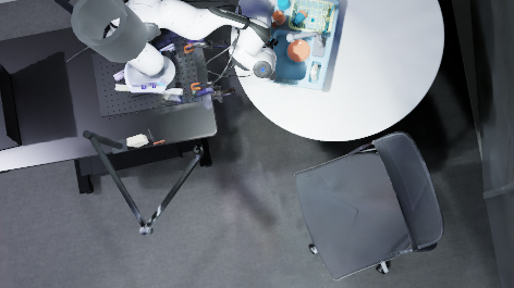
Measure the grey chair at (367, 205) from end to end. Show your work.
True size ≈ 51.7 cm
Edge pixels: (345, 154), (390, 259)
Apparent size = √((390 − 345)² + (259 − 154)²) = 114 px
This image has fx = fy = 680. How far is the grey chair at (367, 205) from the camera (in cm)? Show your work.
Depth = focal length × true size / apparent size = 680 × 51.7 / 114 = 308.4 cm
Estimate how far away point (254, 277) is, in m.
3.94
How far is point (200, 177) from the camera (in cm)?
404.6
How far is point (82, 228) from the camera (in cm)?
410.3
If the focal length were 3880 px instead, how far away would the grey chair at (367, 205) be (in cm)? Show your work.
Depth = focal length × true size / apparent size = 3880 × 51.7 / 114 = 1759.6 cm
